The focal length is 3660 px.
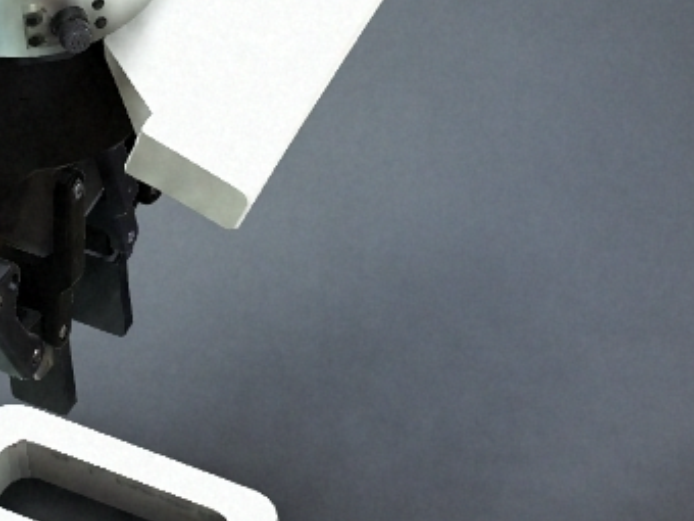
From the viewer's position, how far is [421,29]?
4.750 feet

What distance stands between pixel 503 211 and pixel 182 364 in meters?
0.140

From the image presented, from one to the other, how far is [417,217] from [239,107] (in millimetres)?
316

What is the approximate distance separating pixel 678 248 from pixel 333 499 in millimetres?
174

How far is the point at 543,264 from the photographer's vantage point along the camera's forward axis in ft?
4.464

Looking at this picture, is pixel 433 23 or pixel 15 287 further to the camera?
pixel 433 23

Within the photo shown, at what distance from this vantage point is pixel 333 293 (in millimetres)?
1354

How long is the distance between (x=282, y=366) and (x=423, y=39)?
17.8cm

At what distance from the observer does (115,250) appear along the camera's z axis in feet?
4.017

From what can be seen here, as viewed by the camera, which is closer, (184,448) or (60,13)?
(60,13)

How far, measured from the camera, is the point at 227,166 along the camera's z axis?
1056 millimetres

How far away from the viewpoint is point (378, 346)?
52.58 inches

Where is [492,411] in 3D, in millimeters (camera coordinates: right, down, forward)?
(52, 54, 1313)

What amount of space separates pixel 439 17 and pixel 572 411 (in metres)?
0.211

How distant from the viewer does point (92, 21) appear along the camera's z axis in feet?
3.550

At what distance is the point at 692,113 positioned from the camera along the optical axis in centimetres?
141.2

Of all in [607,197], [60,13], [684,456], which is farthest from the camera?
[607,197]

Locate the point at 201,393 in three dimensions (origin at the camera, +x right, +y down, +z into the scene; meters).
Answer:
(-0.053, 0.048, 1.323)

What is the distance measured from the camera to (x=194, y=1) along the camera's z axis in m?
1.095

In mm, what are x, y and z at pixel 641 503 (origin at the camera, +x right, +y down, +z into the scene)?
(104, 85, 1282)

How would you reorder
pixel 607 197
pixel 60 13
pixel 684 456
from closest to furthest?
pixel 60 13 → pixel 684 456 → pixel 607 197

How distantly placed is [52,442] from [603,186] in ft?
0.803
